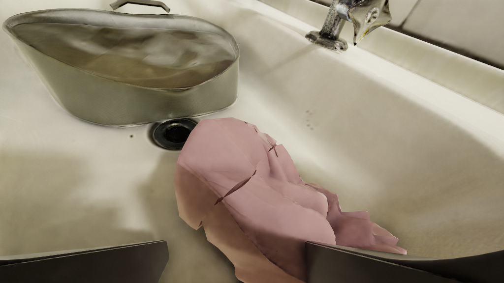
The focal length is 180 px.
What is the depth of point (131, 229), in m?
0.120
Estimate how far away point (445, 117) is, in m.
0.134
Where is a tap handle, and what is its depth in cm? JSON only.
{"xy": [372, 12], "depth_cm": 16.5}
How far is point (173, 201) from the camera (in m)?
0.140
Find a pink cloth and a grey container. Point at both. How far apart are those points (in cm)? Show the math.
Pink cloth: at (243, 207), depth ≈ 8.5 cm
Grey container: at (89, 79), depth ≈ 14.9 cm
Offset in the image plane ≈ 15.5 cm
Depth offset = 14.9 - 8.5 = 6.4 cm
Total distance = √(offset in the image plane² + depth offset²) = √(15.5² + 6.4²) = 16.8 cm
